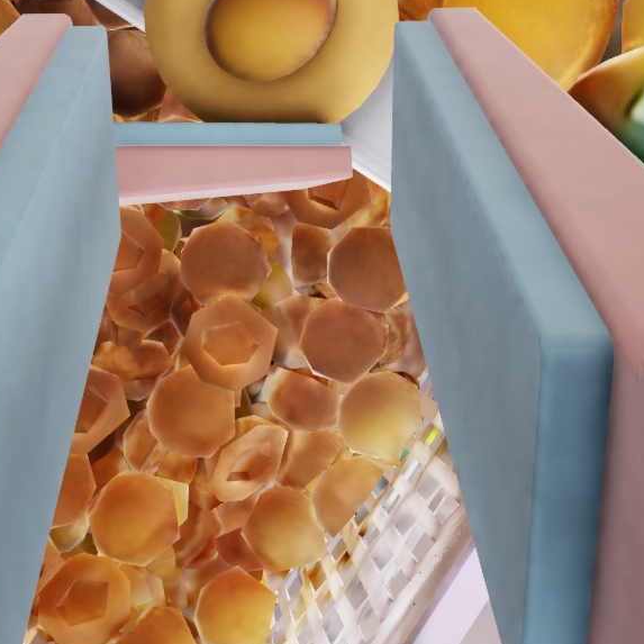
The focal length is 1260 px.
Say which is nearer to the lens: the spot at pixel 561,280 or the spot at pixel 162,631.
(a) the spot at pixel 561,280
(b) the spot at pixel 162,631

a

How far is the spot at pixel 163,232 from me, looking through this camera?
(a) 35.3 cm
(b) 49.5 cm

b

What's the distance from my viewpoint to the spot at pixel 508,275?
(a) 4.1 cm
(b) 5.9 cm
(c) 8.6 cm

b

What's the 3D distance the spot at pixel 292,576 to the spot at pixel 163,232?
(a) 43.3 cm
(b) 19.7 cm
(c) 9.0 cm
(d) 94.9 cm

b

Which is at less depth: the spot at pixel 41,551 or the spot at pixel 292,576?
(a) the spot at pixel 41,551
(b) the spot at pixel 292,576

a

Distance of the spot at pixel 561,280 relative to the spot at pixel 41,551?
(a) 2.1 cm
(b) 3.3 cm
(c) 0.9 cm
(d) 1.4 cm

b

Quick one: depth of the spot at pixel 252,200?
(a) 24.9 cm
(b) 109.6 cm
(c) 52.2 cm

c

